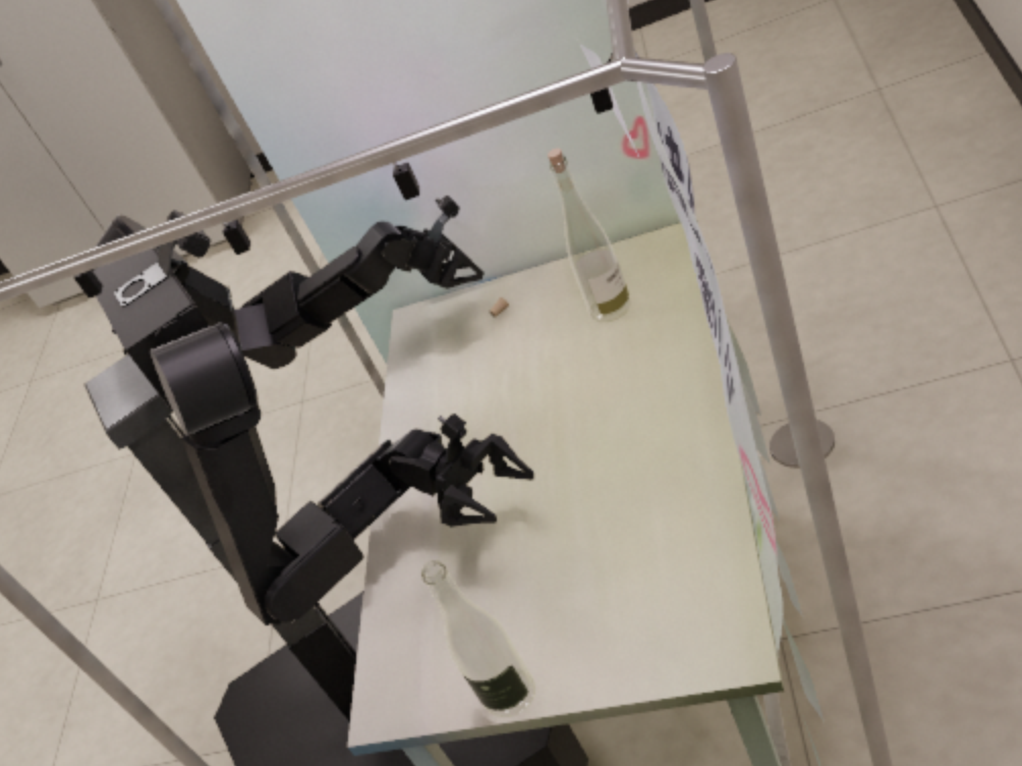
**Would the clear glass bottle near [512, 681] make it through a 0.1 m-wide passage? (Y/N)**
Y

